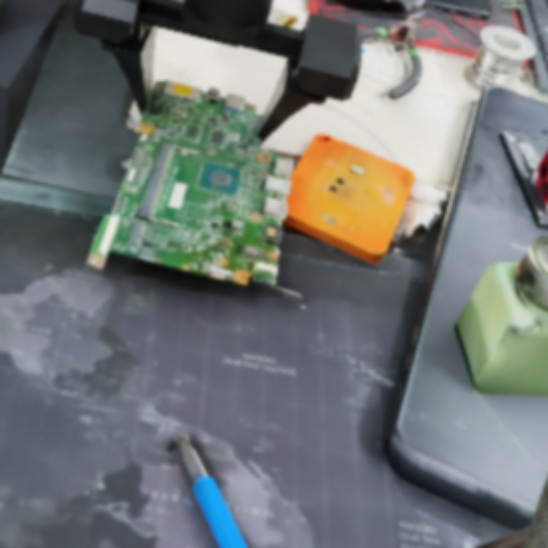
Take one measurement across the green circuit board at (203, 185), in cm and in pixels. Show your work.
Physical span ~ 10.6 cm
Edges: (127, 173), (285, 199)
Span in the image = sqrt((285 - 127)**2 + (199 - 173)**2) = 160 px
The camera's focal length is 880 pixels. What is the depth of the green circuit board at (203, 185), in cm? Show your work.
Depth = focal length * physical span / span in the image = 880 * 10.6 / 160 = 58.3 cm
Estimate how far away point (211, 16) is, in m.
0.551
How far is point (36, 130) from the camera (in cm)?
65.2
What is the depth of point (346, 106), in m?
0.728
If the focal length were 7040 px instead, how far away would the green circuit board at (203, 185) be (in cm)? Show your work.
Depth = focal length * physical span / span in the image = 7040 * 10.6 / 160 = 466.4 cm
